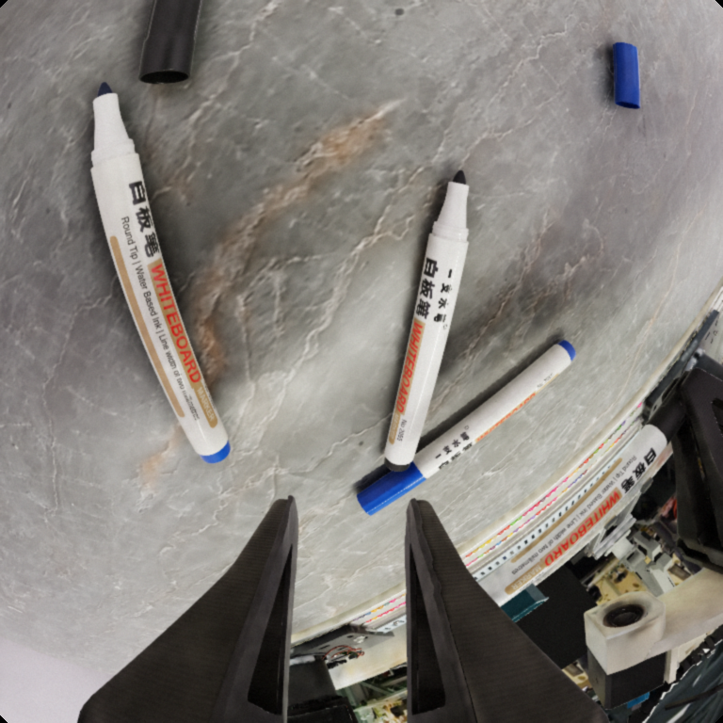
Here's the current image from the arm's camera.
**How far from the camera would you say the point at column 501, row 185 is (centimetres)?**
11.3

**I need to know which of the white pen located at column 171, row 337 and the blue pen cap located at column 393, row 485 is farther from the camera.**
blue pen cap

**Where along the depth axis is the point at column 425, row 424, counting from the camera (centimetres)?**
16.3

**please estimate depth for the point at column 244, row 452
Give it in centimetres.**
13.4

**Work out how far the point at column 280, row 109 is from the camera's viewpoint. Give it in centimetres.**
7.8

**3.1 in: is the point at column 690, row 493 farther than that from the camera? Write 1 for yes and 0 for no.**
1

